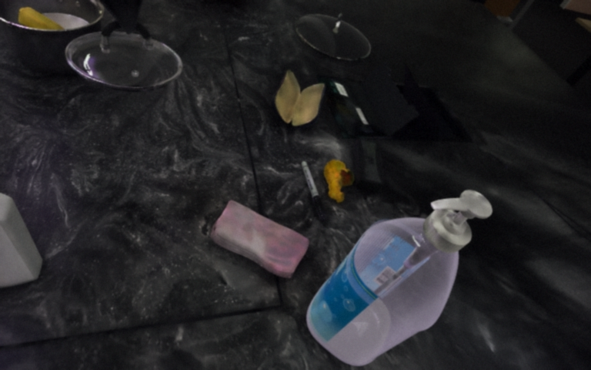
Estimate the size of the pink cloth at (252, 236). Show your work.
Real span ≈ 13.7 cm
Edge pixels: (218, 218), (299, 260)
Span in the image = √((299 - 218)² + (260 - 218)²) = 91 px
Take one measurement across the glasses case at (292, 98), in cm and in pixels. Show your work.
Real span ≈ 10.0 cm
Edge pixels: (275, 92), (320, 110)
Span in the image = √((320 - 275)² + (110 - 92)²) = 48 px
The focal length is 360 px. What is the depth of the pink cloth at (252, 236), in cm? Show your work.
Distance from the camera = focal length · real span / span in the image = 360 · 13.7 / 91 = 54.2 cm
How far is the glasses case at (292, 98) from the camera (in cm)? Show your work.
Distance from the camera = focal length · real span / span in the image = 360 · 10.0 / 48 = 75.0 cm
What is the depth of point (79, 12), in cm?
72.6
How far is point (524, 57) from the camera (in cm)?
141.7
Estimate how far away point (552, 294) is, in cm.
66.8
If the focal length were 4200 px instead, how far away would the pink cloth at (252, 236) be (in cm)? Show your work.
Distance from the camera = focal length · real span / span in the image = 4200 · 13.7 / 91 = 632.3 cm
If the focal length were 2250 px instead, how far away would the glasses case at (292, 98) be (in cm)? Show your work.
Distance from the camera = focal length · real span / span in the image = 2250 · 10.0 / 48 = 468.8 cm
